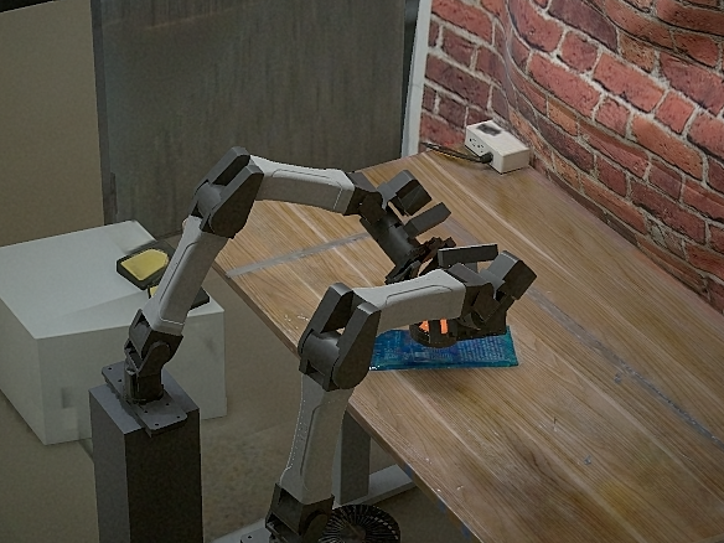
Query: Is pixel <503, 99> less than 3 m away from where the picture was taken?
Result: No
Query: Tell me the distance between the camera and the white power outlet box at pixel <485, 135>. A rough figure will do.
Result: Around 3.8 m.
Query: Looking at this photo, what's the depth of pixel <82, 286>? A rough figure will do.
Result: Maybe 4.4 m.
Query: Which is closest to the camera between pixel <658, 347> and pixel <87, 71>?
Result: I'd say pixel <658, 347>.
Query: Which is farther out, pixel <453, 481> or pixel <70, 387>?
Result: It's pixel <70, 387>.
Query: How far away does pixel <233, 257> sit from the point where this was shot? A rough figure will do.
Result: Depth: 3.5 m.
